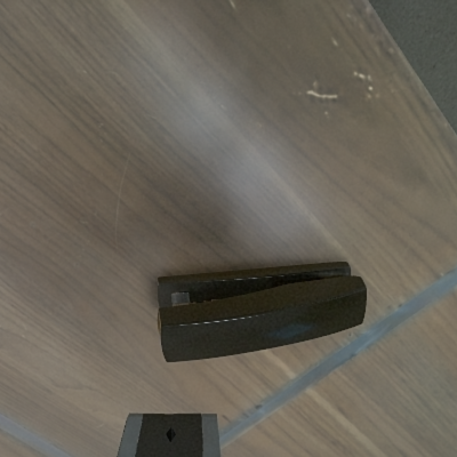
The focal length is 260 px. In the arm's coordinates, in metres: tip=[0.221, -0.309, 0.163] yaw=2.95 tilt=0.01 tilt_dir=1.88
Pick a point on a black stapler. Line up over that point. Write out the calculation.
Black stapler: at (296, 307)
Going straight down, the gripper lands at: (185, 264)
Offset right in the image ~ 0.074 m
Offset up in the image ~ -0.007 m
Image right, in the arm's axes = (cos(yaw), sin(yaw)) = (cos(2.95), sin(2.95)) = (-0.982, 0.190)
Image up, in the arm's axes = (-sin(yaw), cos(yaw)) = (-0.190, -0.982)
Move = offset right * image right + offset up * image up = 0.074 * (-0.982, 0.190) + (-0.007) * (-0.190, -0.982) = (-0.071, 0.021) m
New position = tip + move = (0.221, -0.309) + (-0.071, 0.021) = (0.150, -0.288) m
Distance to move = sqrt((-0.071)**2 + 0.021**2) = 0.074 m
Lined up already (within 0.02 m)? 0.074 >= 0.02, so no
